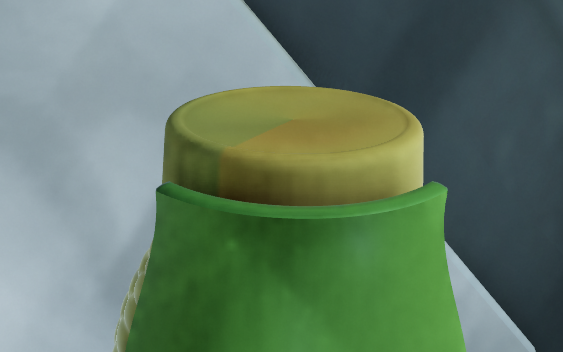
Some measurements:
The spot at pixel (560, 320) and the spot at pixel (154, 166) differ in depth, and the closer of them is the spot at pixel (154, 166).
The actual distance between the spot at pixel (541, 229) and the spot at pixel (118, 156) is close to 0.177 m.
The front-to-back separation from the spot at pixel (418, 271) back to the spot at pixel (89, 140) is 0.121 m.
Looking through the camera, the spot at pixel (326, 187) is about 0.086 m away.
